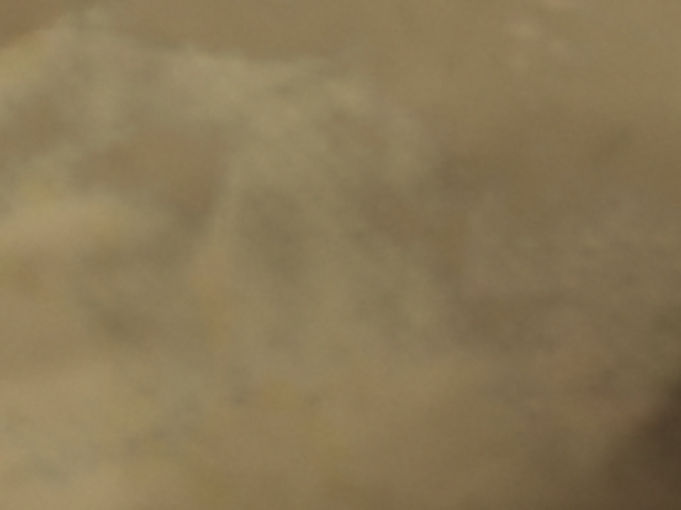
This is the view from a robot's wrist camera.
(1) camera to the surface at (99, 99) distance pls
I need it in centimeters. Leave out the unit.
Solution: 8.6
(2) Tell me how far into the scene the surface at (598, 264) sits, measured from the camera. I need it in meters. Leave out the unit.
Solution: 0.088
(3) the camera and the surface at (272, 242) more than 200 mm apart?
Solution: no
